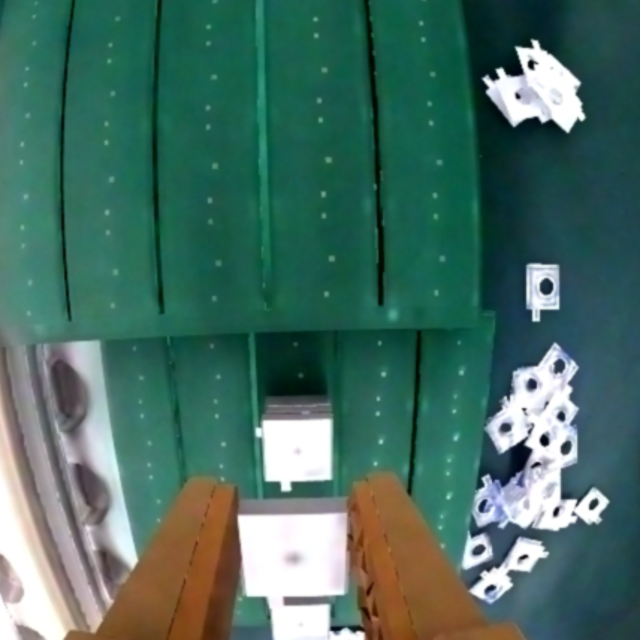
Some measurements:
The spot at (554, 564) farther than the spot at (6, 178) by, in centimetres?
8.3 cm behind.
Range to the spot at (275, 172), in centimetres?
Estimated at 8.8 cm.
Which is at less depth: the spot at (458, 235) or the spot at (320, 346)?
Going with the spot at (458, 235).
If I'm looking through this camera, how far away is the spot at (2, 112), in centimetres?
Somewhere near 8.3 cm.
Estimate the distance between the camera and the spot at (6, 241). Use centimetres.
The depth is 8.7 cm.
